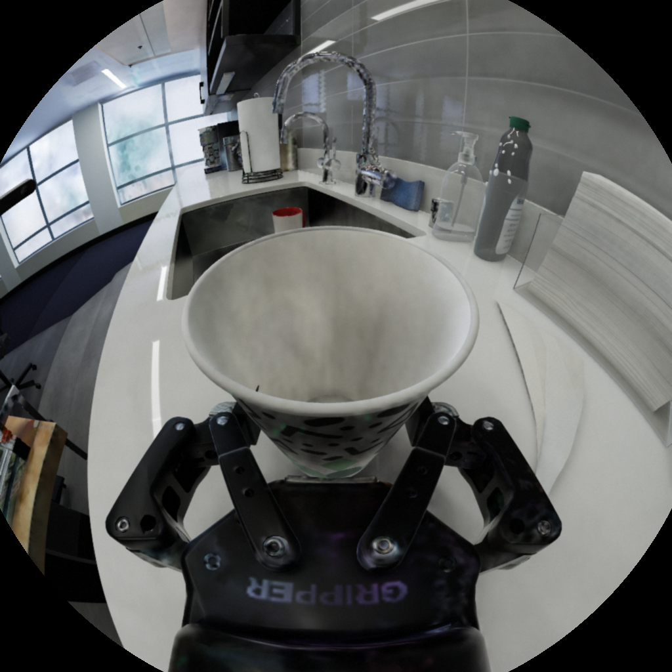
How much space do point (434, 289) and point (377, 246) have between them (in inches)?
1.28

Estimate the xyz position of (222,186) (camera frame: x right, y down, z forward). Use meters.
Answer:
(-0.435, -0.577, 0.822)

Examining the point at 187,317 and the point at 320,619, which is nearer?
the point at 320,619

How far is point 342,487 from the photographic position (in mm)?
70

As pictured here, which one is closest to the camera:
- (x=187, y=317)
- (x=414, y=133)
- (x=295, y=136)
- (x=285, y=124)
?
(x=187, y=317)

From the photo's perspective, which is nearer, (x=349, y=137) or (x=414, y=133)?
(x=414, y=133)

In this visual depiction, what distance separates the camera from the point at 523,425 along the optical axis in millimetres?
151

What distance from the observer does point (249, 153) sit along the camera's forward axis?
707 mm

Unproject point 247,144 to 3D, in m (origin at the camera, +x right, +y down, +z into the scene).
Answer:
(-0.309, -0.664, 0.697)

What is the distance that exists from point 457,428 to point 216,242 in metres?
0.85

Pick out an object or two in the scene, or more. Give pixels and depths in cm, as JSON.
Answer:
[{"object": "clear pump soap bottle", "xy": [459, 224], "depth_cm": 35.6}, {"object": "clear towel holder", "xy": [554, 258], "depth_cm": 21.1}, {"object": "paper towel roll", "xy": [263, 151], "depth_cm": 72.2}, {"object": "white napkin", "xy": [552, 366], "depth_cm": 18.7}, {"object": "patterned paper cup", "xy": [300, 307], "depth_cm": 12.8}, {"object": "tall chrome tap spout", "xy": [295, 67], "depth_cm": 35.2}]

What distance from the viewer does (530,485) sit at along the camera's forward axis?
58 mm

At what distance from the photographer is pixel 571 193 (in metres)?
0.23

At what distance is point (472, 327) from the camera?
2.37 inches

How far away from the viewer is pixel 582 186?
15.4 cm

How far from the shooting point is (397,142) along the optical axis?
0.49 meters

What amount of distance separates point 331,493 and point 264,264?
0.298ft

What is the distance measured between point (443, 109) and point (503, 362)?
0.49 metres
